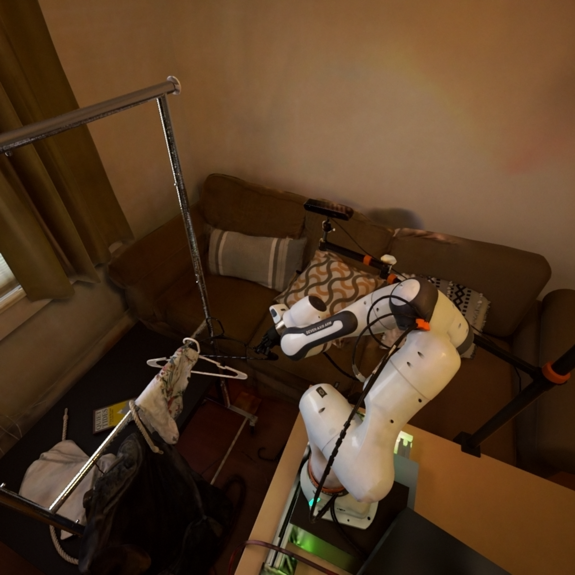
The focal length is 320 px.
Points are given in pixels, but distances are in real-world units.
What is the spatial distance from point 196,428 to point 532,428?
5.233 ft

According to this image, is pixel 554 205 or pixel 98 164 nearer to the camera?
pixel 98 164

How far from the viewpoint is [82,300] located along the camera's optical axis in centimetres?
183.2

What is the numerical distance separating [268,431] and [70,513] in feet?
3.10

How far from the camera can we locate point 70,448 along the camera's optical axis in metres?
1.23

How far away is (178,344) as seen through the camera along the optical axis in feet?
5.38

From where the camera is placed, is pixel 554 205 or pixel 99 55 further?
pixel 554 205

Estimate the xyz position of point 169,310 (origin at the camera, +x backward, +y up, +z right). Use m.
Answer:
(-1.792, -0.129, -0.659)

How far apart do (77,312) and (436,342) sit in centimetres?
191.4

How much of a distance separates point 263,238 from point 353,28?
1.11 m

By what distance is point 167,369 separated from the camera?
3.524 feet

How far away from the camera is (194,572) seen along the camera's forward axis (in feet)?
4.36

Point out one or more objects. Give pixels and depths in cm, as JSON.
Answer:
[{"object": "grey striped pillow", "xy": [271, 258], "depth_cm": 185.7}, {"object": "clothes rack", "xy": [55, 123], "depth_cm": 52.6}, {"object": "white floral cloth", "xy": [162, 416], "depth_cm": 107.0}]

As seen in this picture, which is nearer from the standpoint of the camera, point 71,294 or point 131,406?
point 131,406

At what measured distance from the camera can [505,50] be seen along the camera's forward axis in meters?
1.39

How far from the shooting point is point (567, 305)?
1.56 meters

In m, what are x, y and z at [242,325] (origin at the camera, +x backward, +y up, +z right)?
(-1.726, -0.202, -0.241)

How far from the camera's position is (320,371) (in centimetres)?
157.7
